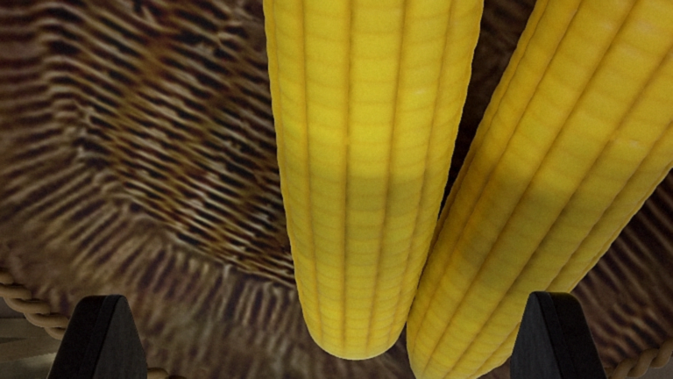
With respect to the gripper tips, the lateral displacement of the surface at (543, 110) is 5.1 cm right.
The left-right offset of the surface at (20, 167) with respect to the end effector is 9.8 cm left.
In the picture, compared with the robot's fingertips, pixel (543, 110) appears higher.
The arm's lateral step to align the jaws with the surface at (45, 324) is 9.9 cm left.
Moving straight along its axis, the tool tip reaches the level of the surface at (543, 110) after 6.4 cm.
